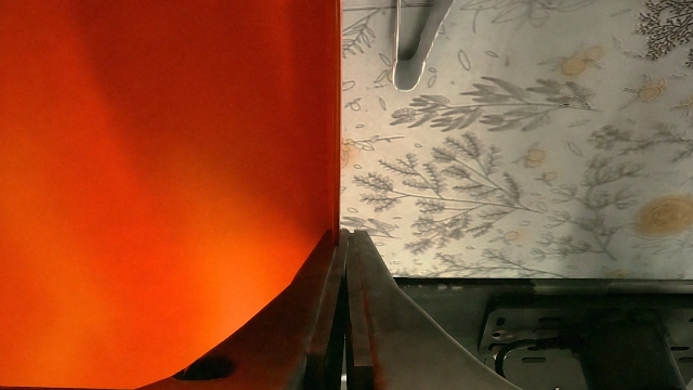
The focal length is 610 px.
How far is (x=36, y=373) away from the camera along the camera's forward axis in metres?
0.20

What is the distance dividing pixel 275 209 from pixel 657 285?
0.39 meters

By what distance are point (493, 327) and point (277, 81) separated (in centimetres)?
37.8

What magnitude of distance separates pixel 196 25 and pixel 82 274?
8.7 centimetres

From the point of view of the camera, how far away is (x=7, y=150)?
0.13 meters

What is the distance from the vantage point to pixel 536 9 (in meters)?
0.29

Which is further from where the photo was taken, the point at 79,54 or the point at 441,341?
the point at 79,54

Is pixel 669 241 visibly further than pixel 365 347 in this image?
Yes

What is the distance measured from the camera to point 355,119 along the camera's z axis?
0.34 metres

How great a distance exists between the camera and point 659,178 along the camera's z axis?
36.7 centimetres

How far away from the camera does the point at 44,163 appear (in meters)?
0.14

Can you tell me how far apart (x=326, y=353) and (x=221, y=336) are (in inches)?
4.40

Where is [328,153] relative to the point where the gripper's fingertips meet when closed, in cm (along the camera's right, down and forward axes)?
(-0.3, -1.5, -1.1)

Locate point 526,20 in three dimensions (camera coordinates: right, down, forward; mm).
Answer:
(86, -84, 294)

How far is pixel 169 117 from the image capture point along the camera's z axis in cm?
12.7

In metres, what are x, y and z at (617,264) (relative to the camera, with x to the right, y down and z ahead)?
(0.188, 0.048, 0.424)

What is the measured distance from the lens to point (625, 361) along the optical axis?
0.42 meters

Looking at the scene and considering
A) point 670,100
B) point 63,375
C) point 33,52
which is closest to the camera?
point 33,52

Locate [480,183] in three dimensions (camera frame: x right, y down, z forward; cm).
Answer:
(8.1, -0.7, 37.0)

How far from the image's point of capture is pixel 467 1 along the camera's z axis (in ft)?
0.94

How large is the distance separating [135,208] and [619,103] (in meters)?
0.27

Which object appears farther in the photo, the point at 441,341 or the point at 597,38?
the point at 597,38

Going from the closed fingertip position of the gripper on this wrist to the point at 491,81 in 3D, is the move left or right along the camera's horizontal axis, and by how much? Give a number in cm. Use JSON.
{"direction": "right", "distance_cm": 7.6}

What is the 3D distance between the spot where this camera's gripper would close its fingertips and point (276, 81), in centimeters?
3.9

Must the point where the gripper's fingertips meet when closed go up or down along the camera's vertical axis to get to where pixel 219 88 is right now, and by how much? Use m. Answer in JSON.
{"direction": "up", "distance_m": 0.027}

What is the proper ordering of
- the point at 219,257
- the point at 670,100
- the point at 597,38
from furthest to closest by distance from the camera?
the point at 670,100, the point at 597,38, the point at 219,257

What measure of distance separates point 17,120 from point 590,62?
0.884ft
